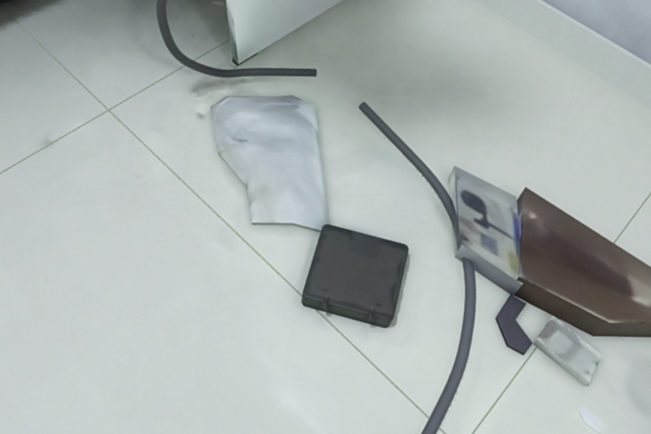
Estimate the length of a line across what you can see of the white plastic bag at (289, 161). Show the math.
Actual size ≈ 13.8 cm
Edges: (231, 169), (321, 157)
Size in the image = √((321 - 231)² + (169 - 157)²) = 91 px
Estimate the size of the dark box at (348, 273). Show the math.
Actual size ≈ 12.1 cm
Edges: (311, 263), (400, 287)
Size in the image = √((400 - 311)² + (287 - 263)²) = 92 px
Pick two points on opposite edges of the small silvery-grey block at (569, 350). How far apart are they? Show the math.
Actual size ≈ 4.6 cm
Edges: (558, 364), (580, 337)
Size in the image = √((580 - 558)² + (364 - 337)²) = 35 px
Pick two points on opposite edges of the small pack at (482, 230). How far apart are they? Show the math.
Actual size ≈ 9.2 cm
Edges: (452, 232), (518, 228)
Size in the image = √((518 - 452)² + (232 - 228)²) = 66 px
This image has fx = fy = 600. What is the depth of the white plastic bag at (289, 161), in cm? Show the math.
Depth = focal length × actual size / size in the image = 600 × 13.8 / 91 = 91.0 cm
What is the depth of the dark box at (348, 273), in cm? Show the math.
Depth = focal length × actual size / size in the image = 600 × 12.1 / 92 = 78.9 cm
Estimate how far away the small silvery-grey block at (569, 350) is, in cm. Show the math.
Depth = focal length × actual size / size in the image = 600 × 4.6 / 35 = 78.9 cm
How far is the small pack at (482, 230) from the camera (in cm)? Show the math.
Depth = focal length × actual size / size in the image = 600 × 9.2 / 66 = 83.6 cm
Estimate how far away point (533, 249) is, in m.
0.81
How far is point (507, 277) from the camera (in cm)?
80.3
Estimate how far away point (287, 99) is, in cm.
96.6
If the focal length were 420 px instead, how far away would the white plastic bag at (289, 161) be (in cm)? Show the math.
Depth = focal length × actual size / size in the image = 420 × 13.8 / 91 = 63.7 cm
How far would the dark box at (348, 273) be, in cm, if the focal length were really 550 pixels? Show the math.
Depth = focal length × actual size / size in the image = 550 × 12.1 / 92 = 72.3 cm
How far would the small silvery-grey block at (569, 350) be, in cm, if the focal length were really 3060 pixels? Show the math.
Depth = focal length × actual size / size in the image = 3060 × 4.6 / 35 = 402.2 cm
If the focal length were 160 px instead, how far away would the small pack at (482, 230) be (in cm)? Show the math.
Depth = focal length × actual size / size in the image = 160 × 9.2 / 66 = 22.3 cm
